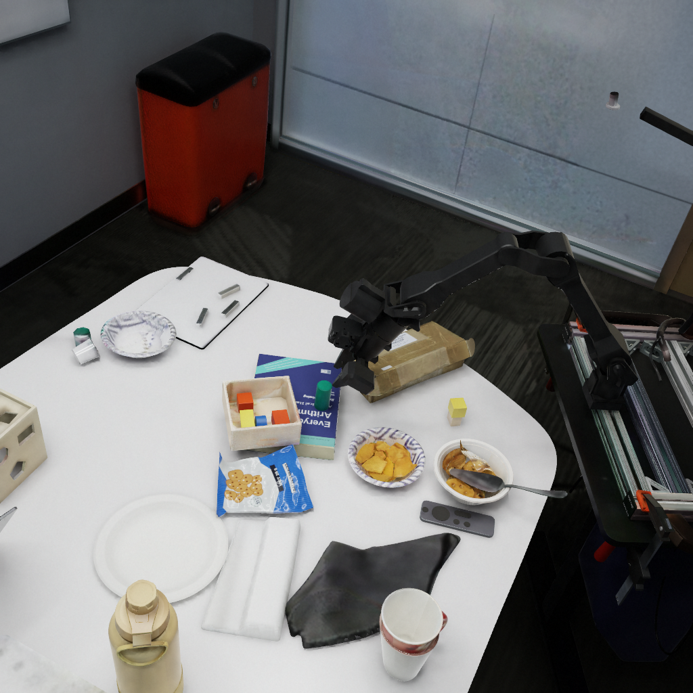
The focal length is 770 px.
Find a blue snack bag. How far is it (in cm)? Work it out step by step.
Pixel: (277, 482)
Endpoints: (217, 482), (304, 478)
Size in the image = √((304 − 217)² + (482 − 478)²) = 87 px
Real size ≈ 16.0 cm
Distance = focal length × real size ÷ size in the image = 770 × 16.0 ÷ 87 = 141.6 cm
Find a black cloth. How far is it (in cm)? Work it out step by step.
Pixel: (345, 608)
Endpoints: (289, 599), (437, 576)
Size in the image = √((437 − 289)² + (599 − 576)²) = 150 px
Real size ≈ 26.4 cm
Distance = focal length × real size ÷ size in the image = 770 × 26.4 ÷ 150 = 135.5 cm
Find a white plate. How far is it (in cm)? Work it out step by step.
Pixel: (191, 558)
Endpoints: (96, 538), (226, 555)
Size in the image = √((226 − 96)² + (555 − 538)²) = 131 px
Real size ≈ 22.5 cm
Distance = focal length × real size ÷ size in the image = 770 × 22.5 ÷ 131 = 132.3 cm
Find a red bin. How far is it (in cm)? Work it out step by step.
Pixel: (209, 126)
Endpoints: (193, 236), (204, 38)
Size in the image = √((204 − 193)² + (236 − 38)²) = 198 px
Real size ≈ 82.5 cm
Distance = focal length × real size ÷ size in the image = 770 × 82.5 ÷ 198 = 320.8 cm
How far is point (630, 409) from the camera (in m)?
1.57
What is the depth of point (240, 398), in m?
1.53
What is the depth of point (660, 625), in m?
1.73
